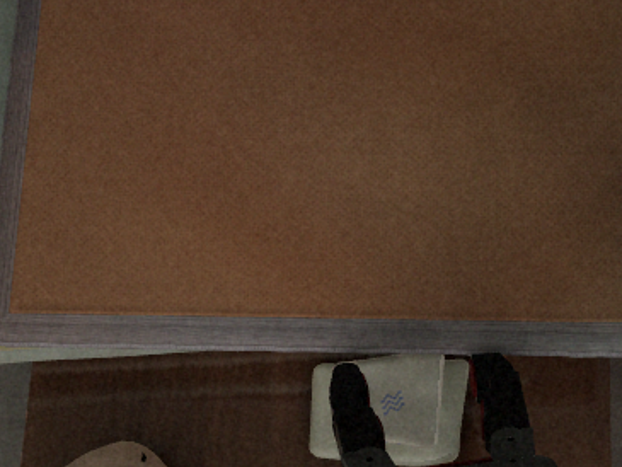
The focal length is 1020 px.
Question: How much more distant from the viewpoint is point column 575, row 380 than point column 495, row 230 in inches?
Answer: 7.4

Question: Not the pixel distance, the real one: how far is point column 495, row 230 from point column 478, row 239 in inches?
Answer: 0.7

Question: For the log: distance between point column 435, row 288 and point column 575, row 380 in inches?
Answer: 11.9

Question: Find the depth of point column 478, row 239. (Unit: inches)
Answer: 39.3

